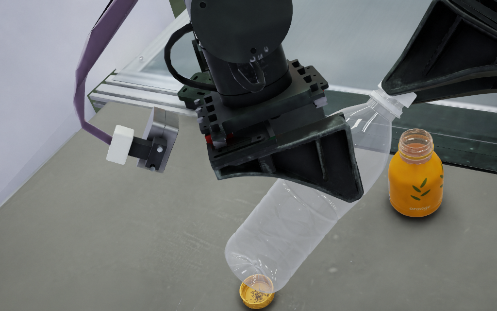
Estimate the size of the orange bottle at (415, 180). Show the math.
True span ≈ 11.2 cm
Endpoints: (415, 128), (415, 217)
Span in pixels = 217 − 128 = 89 px
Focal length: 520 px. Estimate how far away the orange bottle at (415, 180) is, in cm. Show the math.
Distance = focal length × true span / span in pixels = 520 × 11.2 / 89 = 65.4 cm
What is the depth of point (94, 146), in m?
0.902
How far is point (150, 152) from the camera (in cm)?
39.3
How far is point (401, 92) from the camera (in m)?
0.403
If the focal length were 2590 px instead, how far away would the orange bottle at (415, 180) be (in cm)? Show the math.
Distance = focal length × true span / span in pixels = 2590 × 11.2 / 89 = 325.9 cm
